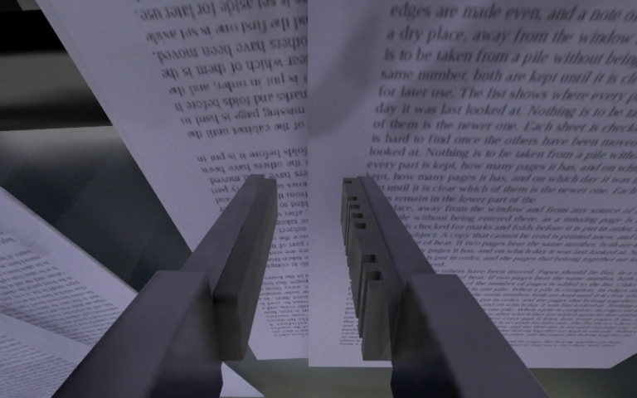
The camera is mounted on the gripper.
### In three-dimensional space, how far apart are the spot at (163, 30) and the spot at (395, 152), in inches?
About 2.8 in

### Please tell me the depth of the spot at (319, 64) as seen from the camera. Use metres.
About 0.082 m

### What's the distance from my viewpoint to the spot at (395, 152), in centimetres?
About 10.0 cm

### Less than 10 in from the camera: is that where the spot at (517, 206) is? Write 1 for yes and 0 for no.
1

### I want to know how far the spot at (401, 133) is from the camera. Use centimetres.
About 9.5 cm

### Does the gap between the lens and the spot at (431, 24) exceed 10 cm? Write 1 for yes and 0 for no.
0

